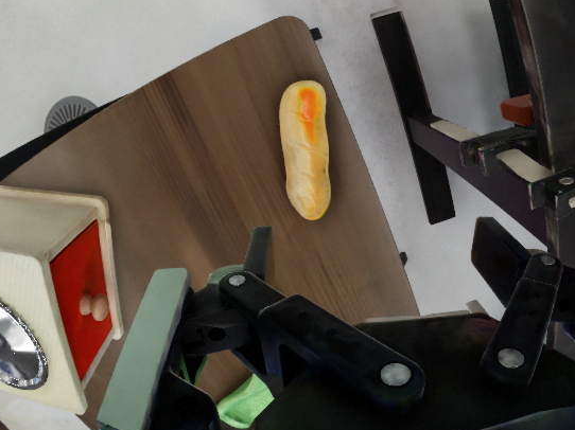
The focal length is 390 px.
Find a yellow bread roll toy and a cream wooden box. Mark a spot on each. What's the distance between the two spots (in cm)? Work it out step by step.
Yellow bread roll toy: at (296, 115), depth ≈ 25.9 cm
Cream wooden box: at (48, 269), depth ≈ 20.7 cm
Difference in the image plane ≈ 18.4 cm
Depth difference = 25.9 - 20.7 = 5.2 cm
Straight-line distance = √(difference in the image plane² + depth difference²) = √(18.4² + 5.2²) = 19.1 cm
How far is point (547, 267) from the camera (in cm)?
10.9
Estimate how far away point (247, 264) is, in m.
0.13
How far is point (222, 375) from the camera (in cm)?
37.2
